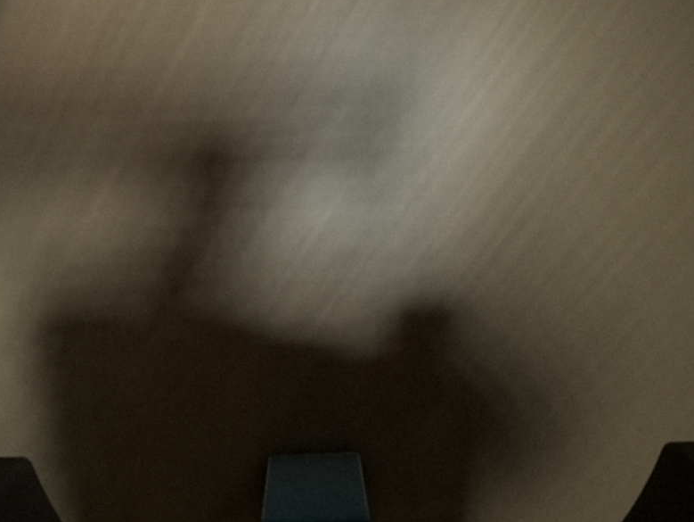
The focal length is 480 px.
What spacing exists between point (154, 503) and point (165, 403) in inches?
1.52

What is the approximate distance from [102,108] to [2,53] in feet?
0.10

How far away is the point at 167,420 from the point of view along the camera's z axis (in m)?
0.15

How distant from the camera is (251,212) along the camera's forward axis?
0.14m

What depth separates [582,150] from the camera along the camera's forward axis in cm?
14.3

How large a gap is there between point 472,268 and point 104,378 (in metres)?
0.12

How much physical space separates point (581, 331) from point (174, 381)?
0.13 meters

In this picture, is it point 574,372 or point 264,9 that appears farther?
point 574,372

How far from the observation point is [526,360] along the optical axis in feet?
0.52

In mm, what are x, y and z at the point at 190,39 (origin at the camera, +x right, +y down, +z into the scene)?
(-42, -60, 127)

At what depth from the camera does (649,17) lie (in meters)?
0.14

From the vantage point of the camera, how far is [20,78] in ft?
0.41

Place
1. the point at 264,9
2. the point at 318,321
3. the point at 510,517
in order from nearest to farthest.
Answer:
the point at 264,9 < the point at 318,321 < the point at 510,517

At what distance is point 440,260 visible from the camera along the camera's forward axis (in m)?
0.15

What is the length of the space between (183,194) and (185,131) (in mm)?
18

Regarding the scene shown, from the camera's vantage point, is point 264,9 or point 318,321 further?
point 318,321

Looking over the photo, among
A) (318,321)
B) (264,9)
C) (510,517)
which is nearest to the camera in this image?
(264,9)

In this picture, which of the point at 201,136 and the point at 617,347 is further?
the point at 617,347

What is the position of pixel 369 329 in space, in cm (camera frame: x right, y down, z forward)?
(0.7, 2.1, 15.1)

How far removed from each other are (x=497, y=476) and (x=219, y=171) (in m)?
0.13

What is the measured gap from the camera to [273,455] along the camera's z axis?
159mm

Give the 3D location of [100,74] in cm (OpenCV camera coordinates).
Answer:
(-6.8, -5.1, 12.7)

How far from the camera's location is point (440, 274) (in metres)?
0.15
